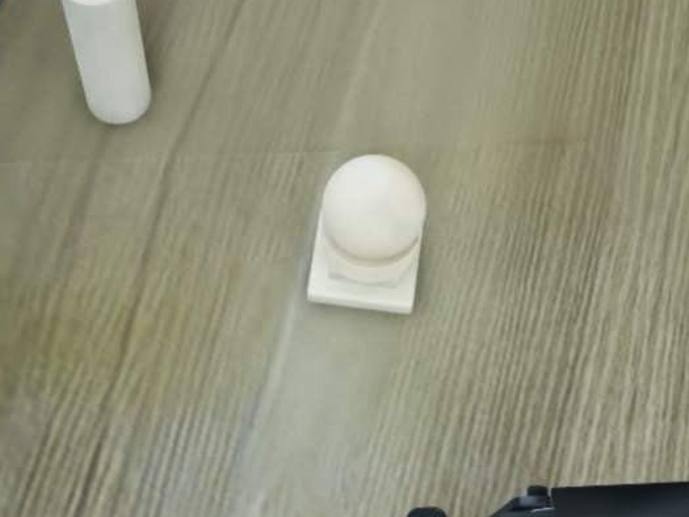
> How far apart are the surface at <366, 34> and the surface at <461, 424> in real space, point to point in m? Tell me briefly.
About 0.195 m, straight-line.
> How far apart are the light wooden ball located at <375, 209> and the tall thick wooden cylinder located at <114, 37> in real space, point to point in m? Tell me briefly.
About 0.132 m, straight-line.
> How far apart are the surface at <406, 305> and the surface at <96, 370> in real space, point to point in m? Tell me briefly.
About 0.132 m, straight-line.
> How far apart are the surface at <305, 461> and the surface at <218, 299> in real space, point to point in m? Tell me briefly.
About 0.080 m, straight-line.
> What's the distance from my viewpoint to the light wooden ball located at <375, 209> in m? Tell me briefly.
0.499 m or so.
> Is the tall thick wooden cylinder located at <114, 37> more distant from the camera than 0.2 m? Reply YES or NO.
YES.
> How far into the scene is the surface at <366, 34>, counting from the camera in m? Answer in a sentence.
Its depth is about 0.619 m.
